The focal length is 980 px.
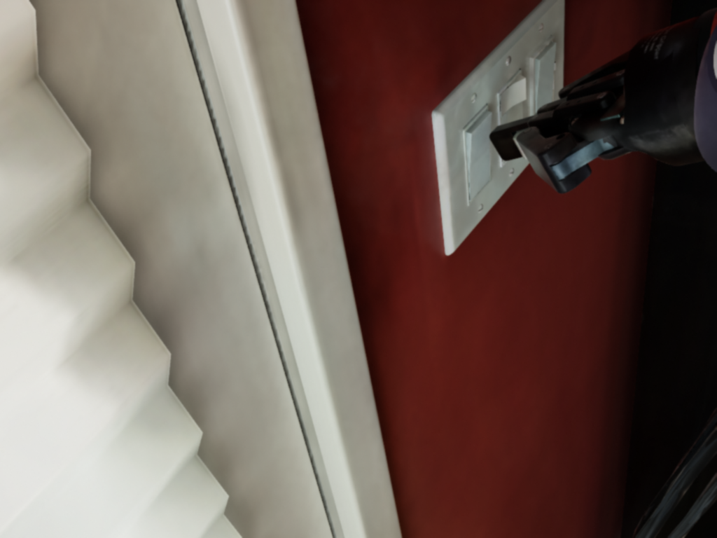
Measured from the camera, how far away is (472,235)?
716 mm

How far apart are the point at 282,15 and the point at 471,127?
235mm

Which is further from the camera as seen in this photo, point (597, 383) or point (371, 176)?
point (597, 383)

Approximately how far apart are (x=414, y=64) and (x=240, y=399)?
0.712 feet

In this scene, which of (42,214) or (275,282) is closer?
(42,214)

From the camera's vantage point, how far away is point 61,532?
1.445 ft

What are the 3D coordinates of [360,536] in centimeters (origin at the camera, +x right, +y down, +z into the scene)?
(0.2, 19.1, 69.6)

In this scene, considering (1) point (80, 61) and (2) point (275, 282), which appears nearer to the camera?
(1) point (80, 61)

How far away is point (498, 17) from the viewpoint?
635mm

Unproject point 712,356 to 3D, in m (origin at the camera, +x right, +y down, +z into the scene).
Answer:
(0.373, 0.093, 1.030)

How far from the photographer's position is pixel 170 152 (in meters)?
0.433

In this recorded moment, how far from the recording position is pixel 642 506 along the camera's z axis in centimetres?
128.9

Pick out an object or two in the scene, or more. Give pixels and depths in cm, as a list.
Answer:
- rocker switch [514,89]: 67.2 cm
- paddle light switch [479,143]: 65.5 cm

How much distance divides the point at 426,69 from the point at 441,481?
39.1cm

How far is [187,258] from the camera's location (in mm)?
466

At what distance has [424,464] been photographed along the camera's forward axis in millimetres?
788

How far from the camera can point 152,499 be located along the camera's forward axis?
494mm

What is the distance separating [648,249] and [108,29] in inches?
28.50
